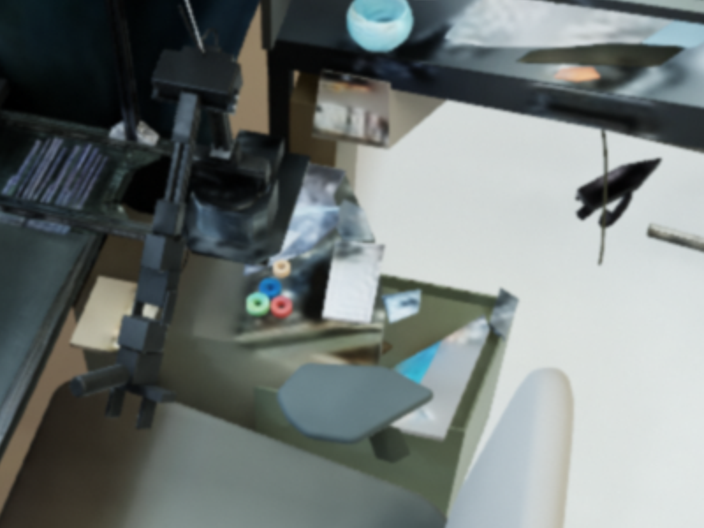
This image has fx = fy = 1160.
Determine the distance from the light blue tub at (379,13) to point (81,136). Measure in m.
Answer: 0.56 meters
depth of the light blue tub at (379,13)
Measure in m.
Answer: 1.99 meters
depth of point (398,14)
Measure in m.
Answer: 1.98 meters
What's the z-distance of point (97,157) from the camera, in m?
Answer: 1.78 meters
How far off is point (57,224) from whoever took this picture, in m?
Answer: 1.69 meters
